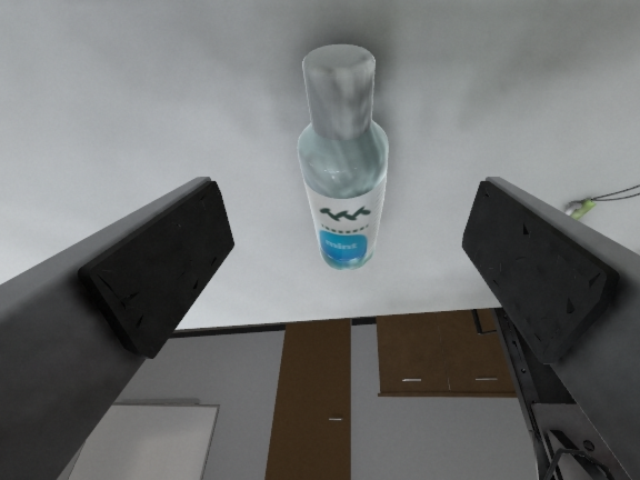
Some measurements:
1. Of the purple plush eggplant keychain located at <573, 211> and the clear small bottle located at <348, 181>, which has the smaller depth?
the clear small bottle
2. is pixel <147, 191> more distant from the lens than pixel <179, 327>
(yes/no)
no
3. Distance of pixel <313, 162> from the lens? (Unit: mm)
101 mm
4. Kindly provide the distance between the purple plush eggplant keychain located at <573, 211> and the clear small bottle located at <348, 181>. (Unit: mm)
170 mm
5. How much farther from the camera is pixel <122, 139> than pixel <245, 109>? (Unit: mm)
23 mm
6. What depth would a depth sensor at the camera report for pixel <569, 469>? (Unit: mm)
233 mm
7. At what distance from the camera does pixel <322, 229> appear? (Unit: mm)
138 mm
